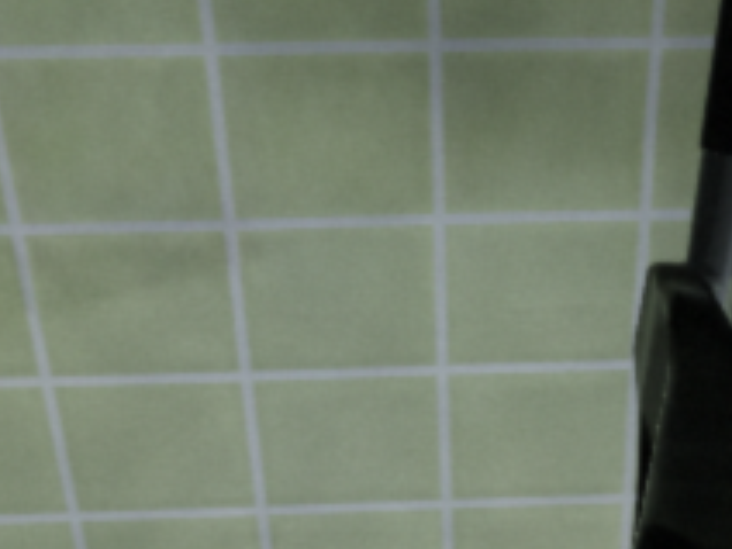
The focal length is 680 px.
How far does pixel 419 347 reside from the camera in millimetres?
168

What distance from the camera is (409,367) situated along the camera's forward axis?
171mm

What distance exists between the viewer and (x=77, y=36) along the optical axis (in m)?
0.146

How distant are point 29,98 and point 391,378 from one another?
102mm

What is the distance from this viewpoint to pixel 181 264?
16.6 centimetres

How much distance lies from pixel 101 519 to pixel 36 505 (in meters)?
0.016

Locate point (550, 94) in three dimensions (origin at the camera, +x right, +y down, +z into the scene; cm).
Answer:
(4.0, -3.9, 13.8)

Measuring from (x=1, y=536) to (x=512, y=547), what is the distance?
131 millimetres

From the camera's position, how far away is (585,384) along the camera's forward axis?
0.168 meters

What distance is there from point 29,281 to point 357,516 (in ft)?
0.322

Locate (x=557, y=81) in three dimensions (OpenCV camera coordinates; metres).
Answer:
(0.042, -0.042, 0.137)

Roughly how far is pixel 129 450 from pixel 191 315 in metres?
0.041

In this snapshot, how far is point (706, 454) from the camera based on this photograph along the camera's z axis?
63 millimetres

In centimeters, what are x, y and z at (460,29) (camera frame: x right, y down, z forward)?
(2.0, -5.2, 13.5)

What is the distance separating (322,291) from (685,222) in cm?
8.6

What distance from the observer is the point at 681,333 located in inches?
3.38

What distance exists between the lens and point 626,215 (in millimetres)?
148

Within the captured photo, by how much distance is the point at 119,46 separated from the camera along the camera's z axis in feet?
0.480
